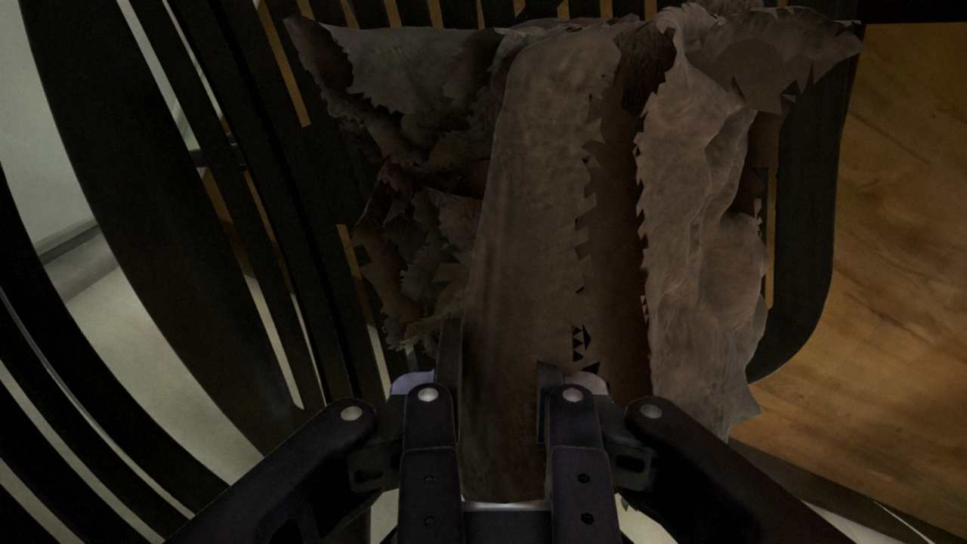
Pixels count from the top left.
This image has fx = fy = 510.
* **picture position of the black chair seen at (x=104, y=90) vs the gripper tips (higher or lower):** Higher
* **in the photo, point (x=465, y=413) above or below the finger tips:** Below
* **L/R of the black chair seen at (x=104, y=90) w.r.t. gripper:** Left
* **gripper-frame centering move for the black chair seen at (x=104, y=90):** 23.2 centimeters left; 6.4 centimeters up
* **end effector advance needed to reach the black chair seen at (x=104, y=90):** 17.6 centimeters
